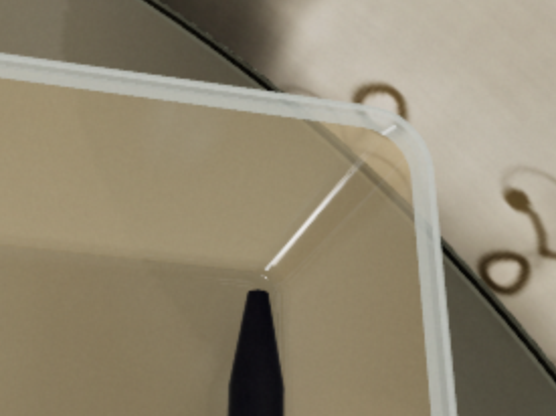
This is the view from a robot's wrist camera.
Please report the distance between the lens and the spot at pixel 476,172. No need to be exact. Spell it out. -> Twenty centimetres
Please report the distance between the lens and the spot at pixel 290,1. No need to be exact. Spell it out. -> Twenty centimetres
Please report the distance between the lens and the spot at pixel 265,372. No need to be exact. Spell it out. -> Seventeen centimetres
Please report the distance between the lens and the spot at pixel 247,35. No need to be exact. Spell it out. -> Twenty-two centimetres
